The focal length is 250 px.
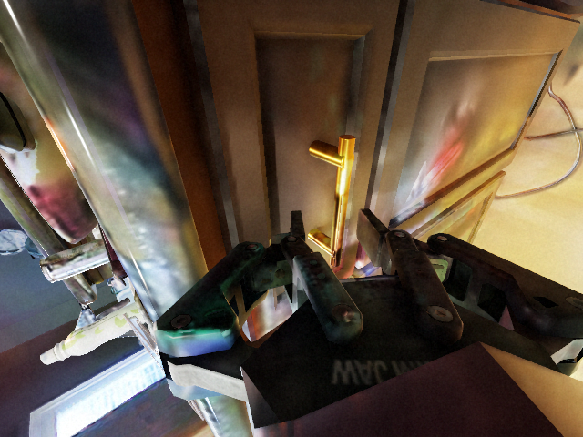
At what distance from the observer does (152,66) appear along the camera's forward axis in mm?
121

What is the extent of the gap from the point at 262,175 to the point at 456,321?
128 mm

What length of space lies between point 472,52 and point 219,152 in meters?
0.293

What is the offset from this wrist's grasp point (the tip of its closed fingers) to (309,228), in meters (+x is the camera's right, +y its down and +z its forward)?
(-0.009, 0.006, 0.053)

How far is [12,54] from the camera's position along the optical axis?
0.074 metres

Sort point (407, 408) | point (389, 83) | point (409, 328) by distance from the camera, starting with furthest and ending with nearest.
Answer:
point (389, 83), point (409, 328), point (407, 408)

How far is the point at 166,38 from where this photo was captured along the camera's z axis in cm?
11.9

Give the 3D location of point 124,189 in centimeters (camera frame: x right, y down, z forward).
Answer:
(-6.6, -1.2, 10.2)

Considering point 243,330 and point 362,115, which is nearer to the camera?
point 362,115

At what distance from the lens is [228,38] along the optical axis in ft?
0.384

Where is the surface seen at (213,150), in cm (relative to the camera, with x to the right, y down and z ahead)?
(-4.3, -3.8, 14.0)

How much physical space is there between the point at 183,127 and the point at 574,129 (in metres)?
0.868

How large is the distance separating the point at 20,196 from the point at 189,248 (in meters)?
0.619

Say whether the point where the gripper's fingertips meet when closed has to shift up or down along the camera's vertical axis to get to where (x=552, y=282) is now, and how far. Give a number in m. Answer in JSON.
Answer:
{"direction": "down", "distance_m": 0.020}

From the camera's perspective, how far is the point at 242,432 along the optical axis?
0.902ft

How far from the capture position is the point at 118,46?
8.3cm

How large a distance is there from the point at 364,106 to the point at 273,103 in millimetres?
80

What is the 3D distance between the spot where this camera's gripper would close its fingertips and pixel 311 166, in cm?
4.8

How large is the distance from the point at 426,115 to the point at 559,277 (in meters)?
0.819

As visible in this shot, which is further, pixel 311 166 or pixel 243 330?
pixel 243 330

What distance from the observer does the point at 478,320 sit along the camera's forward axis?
0.255ft

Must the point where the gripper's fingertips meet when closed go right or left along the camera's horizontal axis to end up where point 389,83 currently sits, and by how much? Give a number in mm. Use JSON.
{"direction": "right", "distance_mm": 57}

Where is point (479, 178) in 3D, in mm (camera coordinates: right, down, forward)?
(371, -79, 490)

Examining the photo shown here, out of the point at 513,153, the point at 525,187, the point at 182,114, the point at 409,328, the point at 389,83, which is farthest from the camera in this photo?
the point at 525,187

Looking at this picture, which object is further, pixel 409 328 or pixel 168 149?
pixel 168 149

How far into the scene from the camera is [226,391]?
2.82 inches

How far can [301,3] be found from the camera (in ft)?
0.427
